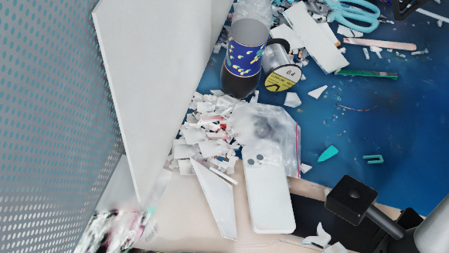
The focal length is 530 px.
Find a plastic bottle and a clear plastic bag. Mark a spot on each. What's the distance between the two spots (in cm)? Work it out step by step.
Plastic bottle: pixel (239, 69), depth ≈ 83.9 cm
Clear plastic bag: pixel (260, 134), depth ≈ 84.0 cm
Offset in the image plane ≈ 10.9 cm
Depth offset = 84.0 − 83.9 = 0.1 cm
Straight-line distance = √(offset in the image plane² + depth offset²) = √(10.9² + 0.1²) = 10.9 cm
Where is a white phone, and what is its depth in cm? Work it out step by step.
Location: (266, 172)
Edges: (247, 192), (288, 186)
Span in the image = √((288 − 247)² + (192 − 186)²) = 41 px
Real span ≈ 6.4 cm
Distance from the camera = focal length × real span ÷ span in the image = 530 × 6.4 ÷ 41 = 82.7 cm
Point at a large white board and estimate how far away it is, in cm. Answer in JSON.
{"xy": [132, 22], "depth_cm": 61.2}
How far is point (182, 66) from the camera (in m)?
0.819
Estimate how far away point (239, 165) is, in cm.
83.1
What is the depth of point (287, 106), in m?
0.900
